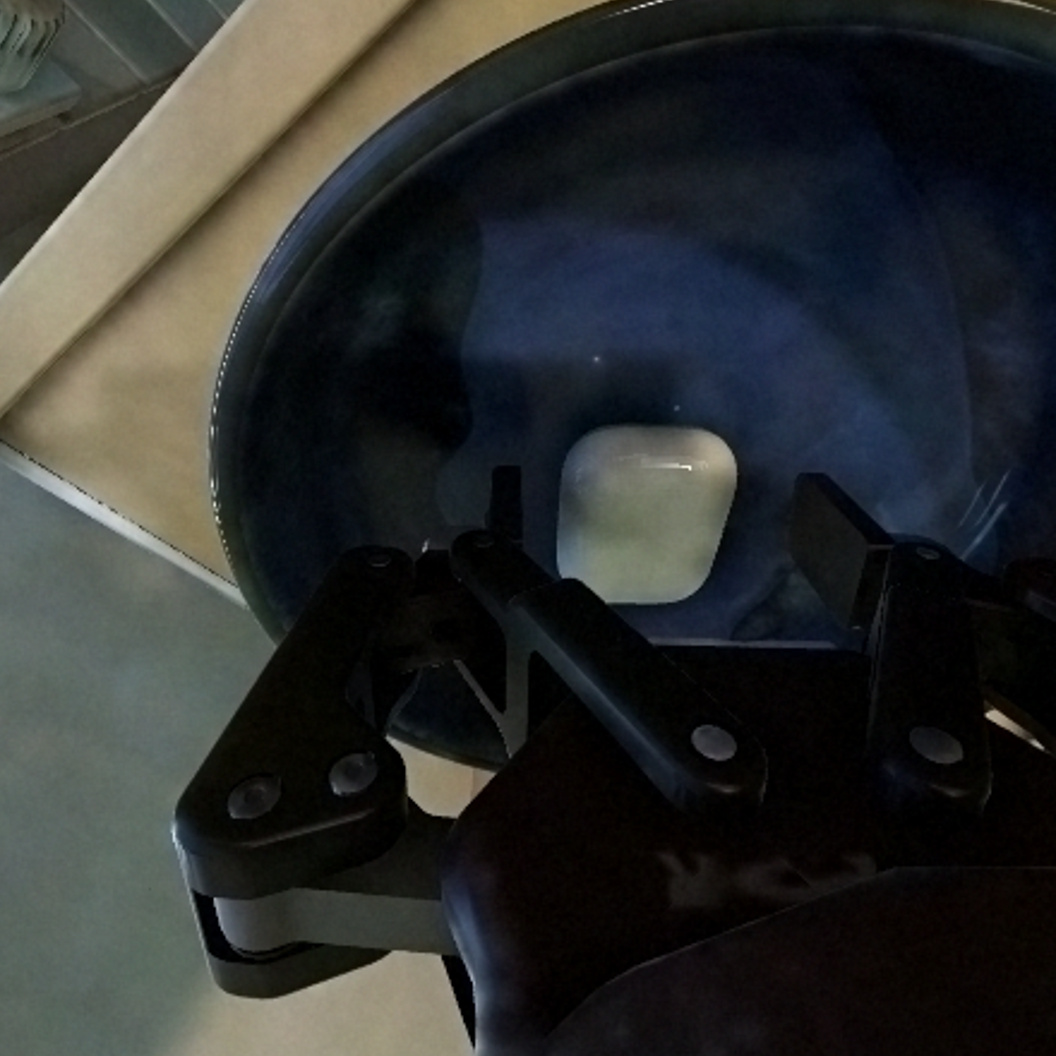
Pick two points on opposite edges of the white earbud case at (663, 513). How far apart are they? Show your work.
True span ≈ 4.2 cm
Endpoints: (559, 513), (727, 513)
Span in the image = 727 - 559 = 168 px
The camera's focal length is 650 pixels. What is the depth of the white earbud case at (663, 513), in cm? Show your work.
Depth = focal length · true span / span in the image = 650 · 4.2 / 168 = 16.2 cm
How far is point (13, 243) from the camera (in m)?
0.375
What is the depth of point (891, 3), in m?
0.065
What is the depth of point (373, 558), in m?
0.113
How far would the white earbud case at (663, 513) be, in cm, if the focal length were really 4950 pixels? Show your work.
Depth = focal length · true span / span in the image = 4950 · 4.2 / 168 = 123.8 cm
